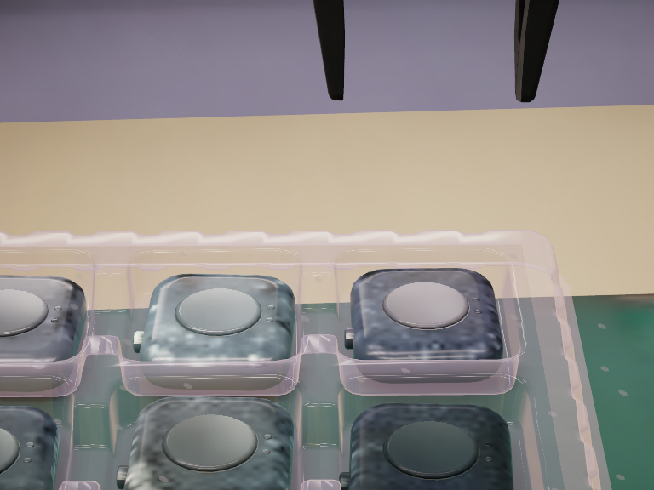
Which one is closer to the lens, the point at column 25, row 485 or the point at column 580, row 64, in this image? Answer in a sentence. Between the point at column 25, row 485 and the point at column 580, row 64, the one closer to the camera is the point at column 25, row 485.
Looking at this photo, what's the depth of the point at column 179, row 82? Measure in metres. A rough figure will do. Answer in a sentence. The point at column 179, row 82 has a depth from the camera of 2.3 m.
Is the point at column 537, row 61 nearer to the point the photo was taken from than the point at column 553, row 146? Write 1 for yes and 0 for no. 1
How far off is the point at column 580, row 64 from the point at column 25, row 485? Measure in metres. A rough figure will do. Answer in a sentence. A straight line from the point at column 25, row 485 to the point at column 580, row 64 would be 1.9 m long.
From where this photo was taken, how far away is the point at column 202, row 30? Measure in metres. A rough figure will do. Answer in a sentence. Seen from the camera, the point at column 202, row 30 lies at a depth of 2.5 m.
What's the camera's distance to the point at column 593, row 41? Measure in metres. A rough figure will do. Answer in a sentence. The depth of the point at column 593, row 41 is 2.4 m.
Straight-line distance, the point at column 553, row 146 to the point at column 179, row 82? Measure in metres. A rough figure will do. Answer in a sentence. Taking depth into account, the point at column 553, row 146 and the point at column 179, row 82 are 0.4 m apart.
